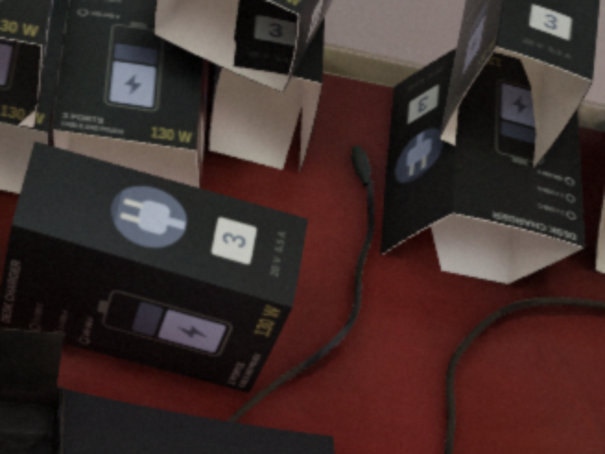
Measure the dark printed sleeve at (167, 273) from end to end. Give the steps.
Physical size ≈ 18.0 cm
Endpoints: (11, 232), (292, 307)
Size in the image = √((292 - 11)² + (307 - 232)²) = 291 px
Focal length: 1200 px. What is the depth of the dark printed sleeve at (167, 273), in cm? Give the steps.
Distance from the camera = focal length × physical size / size in the image = 1200 × 18.0 / 291 = 74.2 cm
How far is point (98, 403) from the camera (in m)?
0.720
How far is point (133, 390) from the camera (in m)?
0.805
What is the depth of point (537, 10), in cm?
85.5
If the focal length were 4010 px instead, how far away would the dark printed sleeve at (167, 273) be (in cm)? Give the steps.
Distance from the camera = focal length × physical size / size in the image = 4010 × 18.0 / 291 = 248.0 cm
